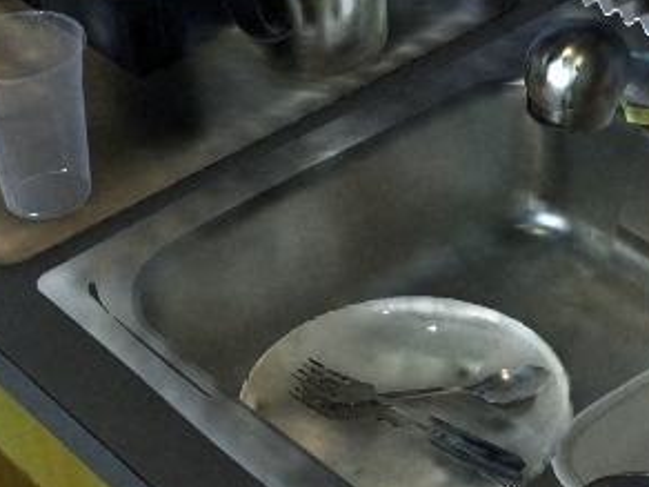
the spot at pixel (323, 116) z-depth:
1.46 m
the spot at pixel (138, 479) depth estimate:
1.18 m
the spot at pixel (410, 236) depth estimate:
1.49 m
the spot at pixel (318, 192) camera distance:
1.41 m
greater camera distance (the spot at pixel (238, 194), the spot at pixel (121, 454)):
the spot at pixel (238, 194)
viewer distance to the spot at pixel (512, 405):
1.37 m
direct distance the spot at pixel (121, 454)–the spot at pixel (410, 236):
0.36 m
